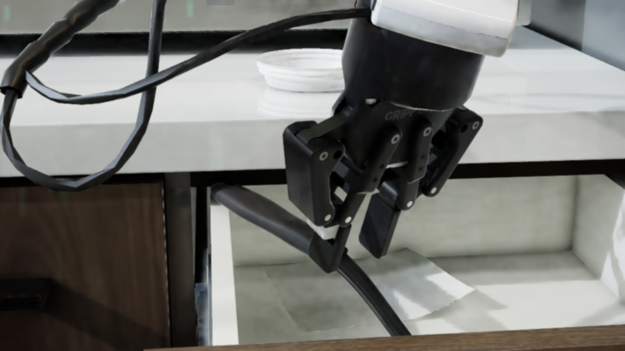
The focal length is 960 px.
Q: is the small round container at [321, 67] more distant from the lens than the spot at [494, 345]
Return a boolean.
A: true
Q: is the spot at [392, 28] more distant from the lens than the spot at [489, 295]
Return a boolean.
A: false
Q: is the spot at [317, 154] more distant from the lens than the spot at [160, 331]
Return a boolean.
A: false
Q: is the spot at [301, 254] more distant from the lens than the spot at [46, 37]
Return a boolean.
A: true
